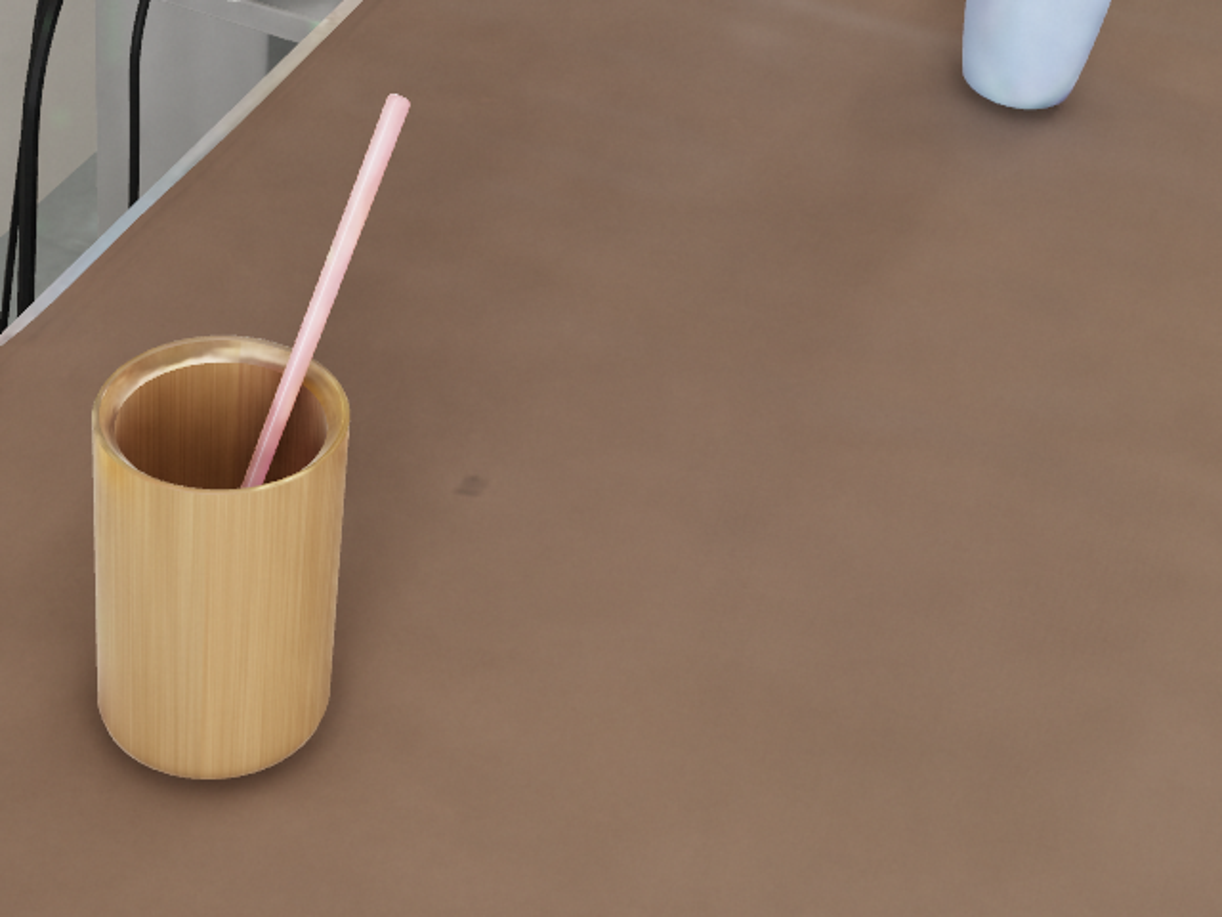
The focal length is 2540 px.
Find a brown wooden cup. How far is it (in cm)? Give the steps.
Location: (193, 570)
Endpoints: (220, 336), (220, 778)
Size in the image = 778 − 336 = 442 px
Physical size ≈ 14.9 cm
Distance from the camera = focal length × physical size / size in the image = 2540 × 14.9 / 442 = 85.6 cm
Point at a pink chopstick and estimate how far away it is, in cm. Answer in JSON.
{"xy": [319, 302], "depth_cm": 82.3}
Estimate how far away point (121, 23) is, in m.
1.57
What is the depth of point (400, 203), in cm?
115.1
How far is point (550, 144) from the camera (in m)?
1.21
